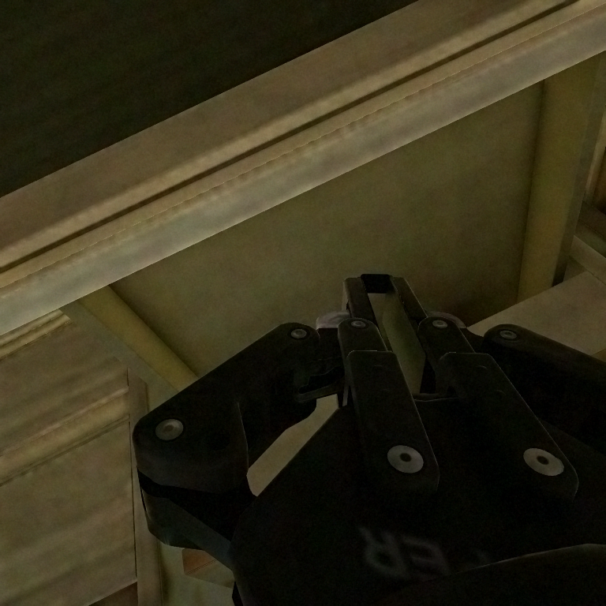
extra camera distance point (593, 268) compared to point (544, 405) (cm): 22.9
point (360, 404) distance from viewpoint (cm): 8.6
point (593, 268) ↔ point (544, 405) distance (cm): 29.2
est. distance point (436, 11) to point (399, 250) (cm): 16.1
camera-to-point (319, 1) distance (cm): 69.1
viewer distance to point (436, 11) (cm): 23.2
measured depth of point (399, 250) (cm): 34.1
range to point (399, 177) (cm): 29.3
